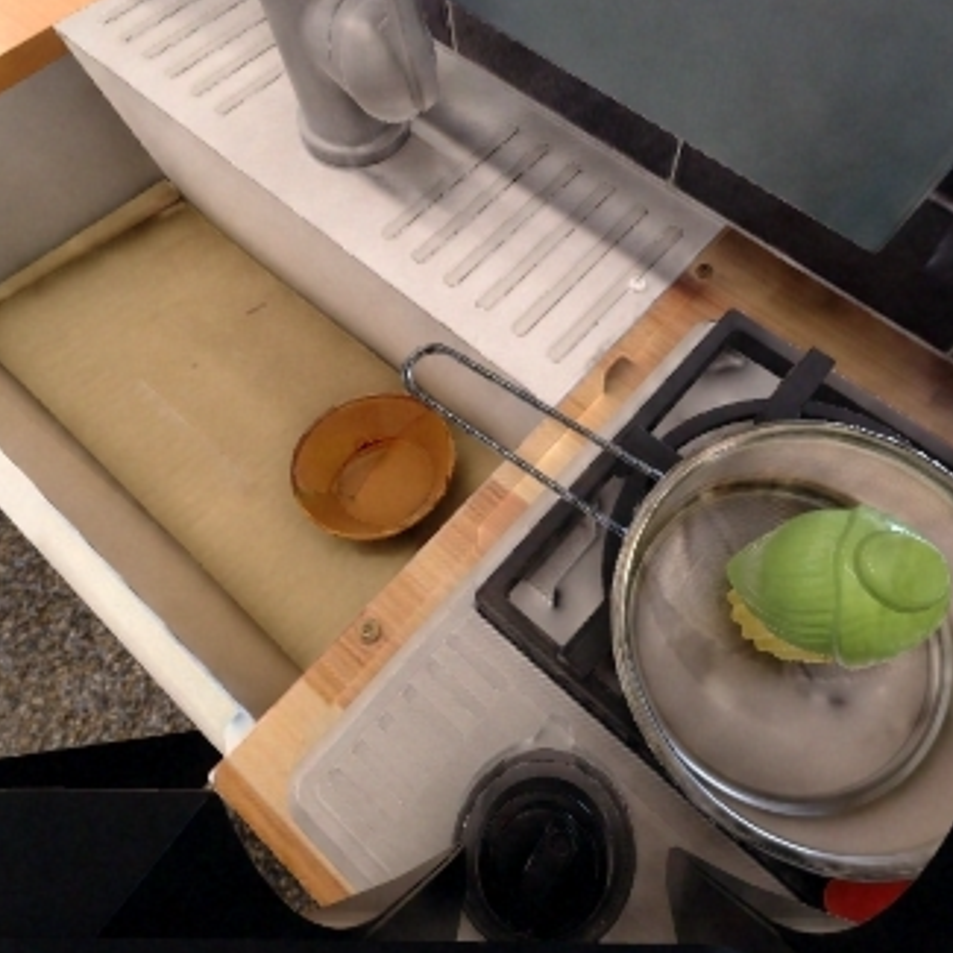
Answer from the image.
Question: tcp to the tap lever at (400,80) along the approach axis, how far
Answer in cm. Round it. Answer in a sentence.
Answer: Measured along the approach axis, the fingertips are short of the tap lever at (400,80) by 13 cm.

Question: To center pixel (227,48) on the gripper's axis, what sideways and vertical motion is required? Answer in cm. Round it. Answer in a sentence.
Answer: The sideways and vertical offset from the gripper's axis to pixel (227,48) is 16 cm to the left and 25 cm up.

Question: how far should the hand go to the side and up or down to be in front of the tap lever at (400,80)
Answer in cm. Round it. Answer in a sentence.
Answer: The sideways and vertical offset from the gripper's axis to the tap lever at (400,80) is 6 cm to the left and 21 cm up.

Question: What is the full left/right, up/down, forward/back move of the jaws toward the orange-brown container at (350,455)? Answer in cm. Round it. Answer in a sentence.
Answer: Relative to the jaws and in their own frame, the orange-brown container at (350,455) is 11 cm to the left, 6 cm up and 18 cm forward.

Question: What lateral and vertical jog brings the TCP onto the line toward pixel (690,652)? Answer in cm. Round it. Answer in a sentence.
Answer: The sideways and vertical offset from the gripper's axis to pixel (690,652) is 3 cm to the right and 4 cm up.

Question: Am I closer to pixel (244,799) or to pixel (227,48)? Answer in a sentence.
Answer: Given pixel (244,799) and pixel (227,48), the closer one to the gripper is pixel (244,799).

